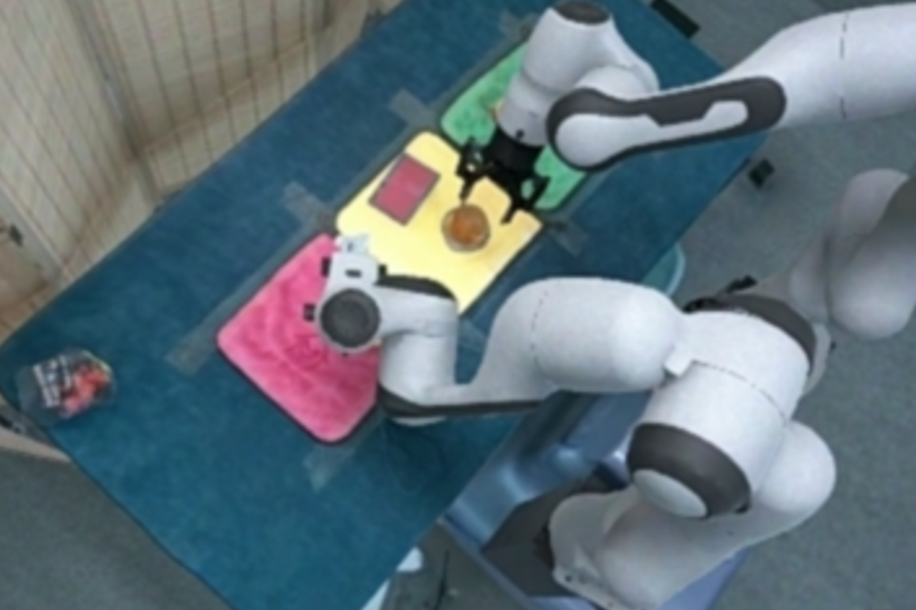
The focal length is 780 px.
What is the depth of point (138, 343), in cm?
131.2
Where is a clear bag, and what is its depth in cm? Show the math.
Position in the image: (73, 385)
Endpoints: (21, 400), (108, 367)
Size in pixels = √((108 − 21)² + (400 − 367)²) = 93 px
True size ≈ 13.6 cm
Distance = focal length × true size ÷ size in pixels = 780 × 13.6 ÷ 93 = 114.1 cm
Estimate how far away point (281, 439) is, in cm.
129.1
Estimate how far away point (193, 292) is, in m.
1.347
